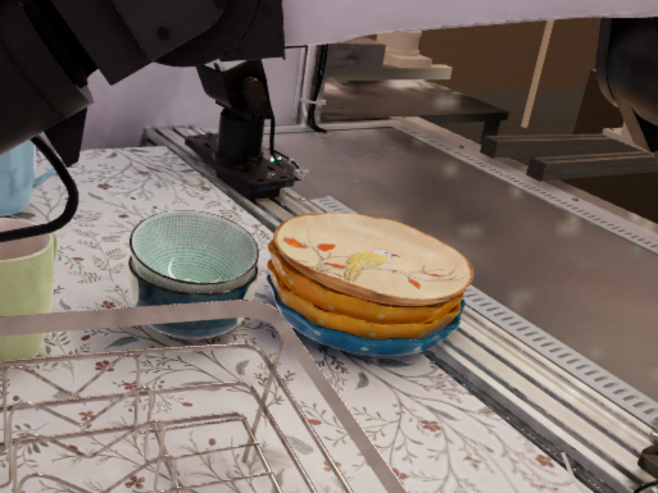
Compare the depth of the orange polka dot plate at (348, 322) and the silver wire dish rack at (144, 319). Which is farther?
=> orange polka dot plate
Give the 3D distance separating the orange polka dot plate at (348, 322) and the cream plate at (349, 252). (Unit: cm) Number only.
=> 11.8
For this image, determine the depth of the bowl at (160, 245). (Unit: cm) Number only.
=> 74.7
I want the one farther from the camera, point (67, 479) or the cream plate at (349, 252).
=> cream plate at (349, 252)
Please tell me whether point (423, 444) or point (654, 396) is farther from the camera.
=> point (654, 396)
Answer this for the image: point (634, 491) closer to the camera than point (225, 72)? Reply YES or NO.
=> YES
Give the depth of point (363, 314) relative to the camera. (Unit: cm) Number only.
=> 70.8
